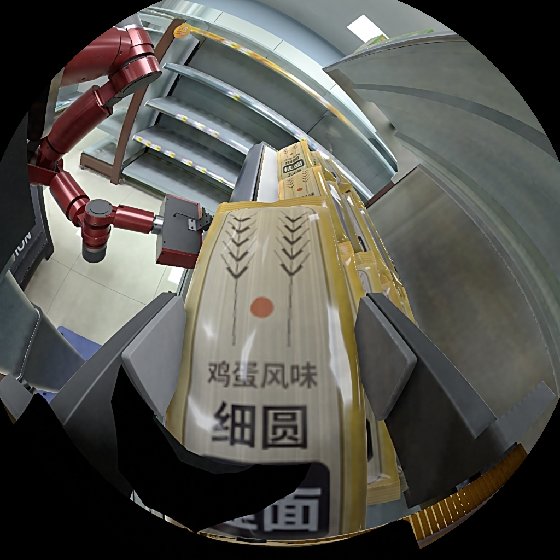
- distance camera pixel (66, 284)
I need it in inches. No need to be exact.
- I'd say 30 in.
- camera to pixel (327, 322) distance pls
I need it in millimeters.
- The depth is 74 mm.
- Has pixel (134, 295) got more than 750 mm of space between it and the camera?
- yes
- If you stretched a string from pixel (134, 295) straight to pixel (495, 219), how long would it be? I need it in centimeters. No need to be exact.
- Around 150 cm.
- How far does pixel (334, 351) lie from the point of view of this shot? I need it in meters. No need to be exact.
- About 0.07 m from the camera.
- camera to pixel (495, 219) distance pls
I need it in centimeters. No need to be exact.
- Roughly 20 cm from the viewpoint.
